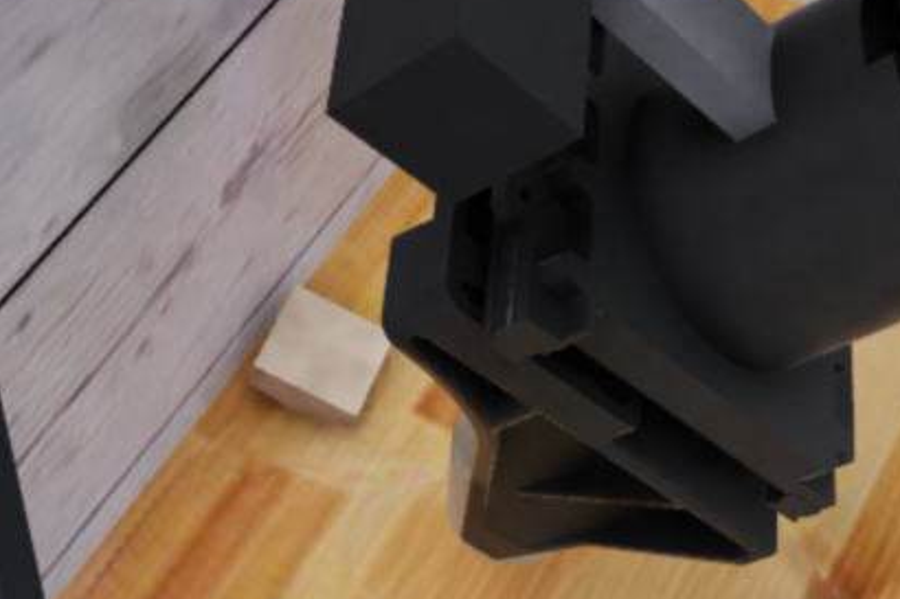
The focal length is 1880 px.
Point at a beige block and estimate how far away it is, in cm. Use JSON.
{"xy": [319, 352], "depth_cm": 51.8}
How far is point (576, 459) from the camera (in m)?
0.378
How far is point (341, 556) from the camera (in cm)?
50.2
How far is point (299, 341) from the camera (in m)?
0.517
